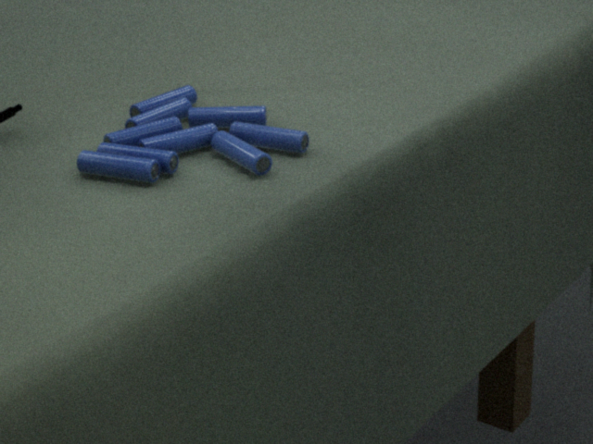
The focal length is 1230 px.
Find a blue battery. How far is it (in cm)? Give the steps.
Location: (122, 170)
Endpoints: (77, 160), (160, 172)
Apparent span = sqrt((160 - 77)**2 + (172 - 160)**2) = 84 px
True span ~ 6.7 cm
Depth = focal length * true span / apparent span = 1230 * 6.7 / 84 = 98.1 cm
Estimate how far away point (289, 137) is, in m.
0.98
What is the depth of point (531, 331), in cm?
153.0
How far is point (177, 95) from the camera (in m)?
1.08
